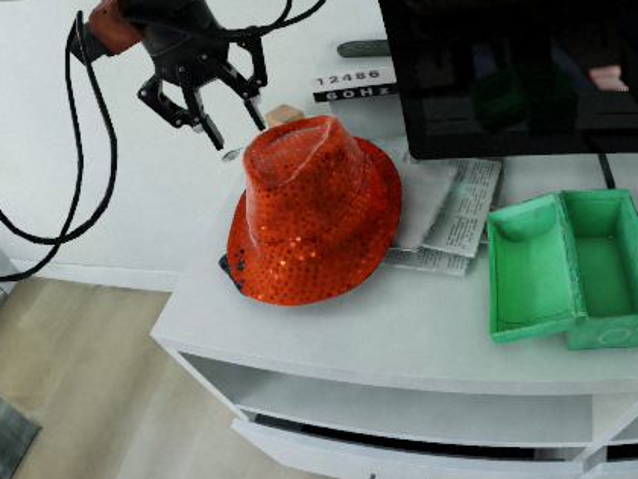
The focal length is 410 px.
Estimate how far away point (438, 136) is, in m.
0.429
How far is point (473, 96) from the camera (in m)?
0.381
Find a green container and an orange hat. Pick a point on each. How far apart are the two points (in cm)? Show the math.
Green container: pixel (614, 279), depth ≈ 28.1 cm
Orange hat: pixel (301, 174), depth ≈ 37.8 cm
Gap in the image plane ≈ 31.2 cm
Depth gap = 37.8 − 28.1 = 9.7 cm
Straight-line distance = √(gap in the image plane² + depth gap²) = √(31.2² + 9.7²) = 32.7 cm
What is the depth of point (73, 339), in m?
1.380
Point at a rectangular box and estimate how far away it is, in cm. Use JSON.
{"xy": [328, 85], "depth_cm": 53.7}
